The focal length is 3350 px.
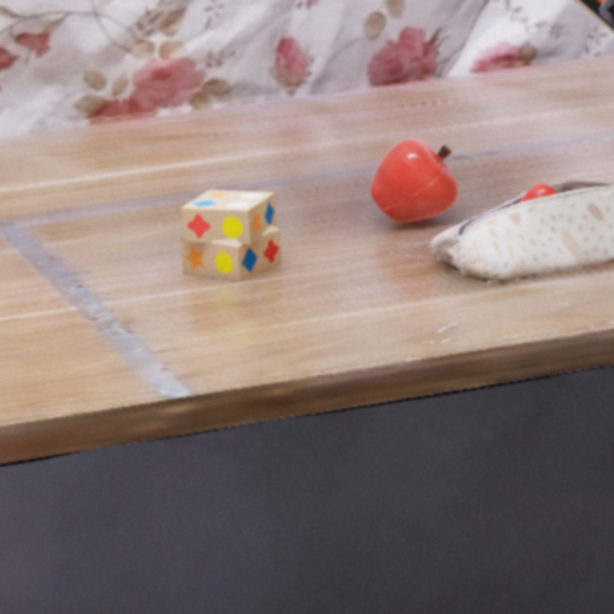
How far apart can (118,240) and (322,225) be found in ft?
0.473

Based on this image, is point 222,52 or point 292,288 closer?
point 292,288

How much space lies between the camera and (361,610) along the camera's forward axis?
3.748 metres

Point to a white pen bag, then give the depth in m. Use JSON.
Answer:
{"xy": [498, 243], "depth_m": 2.193}

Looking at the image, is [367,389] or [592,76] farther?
[592,76]

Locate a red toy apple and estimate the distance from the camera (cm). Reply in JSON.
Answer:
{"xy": [406, 187], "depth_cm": 232.8}

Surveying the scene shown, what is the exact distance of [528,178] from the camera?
2.459 metres

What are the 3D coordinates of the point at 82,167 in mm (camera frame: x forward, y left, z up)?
(2575, 173, 107)

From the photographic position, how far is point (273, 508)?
145.07 inches

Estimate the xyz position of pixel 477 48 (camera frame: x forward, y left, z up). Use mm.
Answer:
(2818, -143, 217)

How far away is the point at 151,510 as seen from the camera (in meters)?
3.635

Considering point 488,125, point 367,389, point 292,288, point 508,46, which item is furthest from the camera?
point 508,46

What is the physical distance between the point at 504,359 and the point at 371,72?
761 millimetres

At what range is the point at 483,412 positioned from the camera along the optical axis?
374.9 cm

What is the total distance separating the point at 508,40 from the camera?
9.252ft

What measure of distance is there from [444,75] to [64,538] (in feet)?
3.221

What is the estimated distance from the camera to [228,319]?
2.151 meters

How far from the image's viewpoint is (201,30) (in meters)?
2.708

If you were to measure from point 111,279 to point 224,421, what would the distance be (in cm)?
27.4

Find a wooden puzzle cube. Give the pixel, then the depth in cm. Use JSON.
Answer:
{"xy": [246, 228], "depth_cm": 222.7}
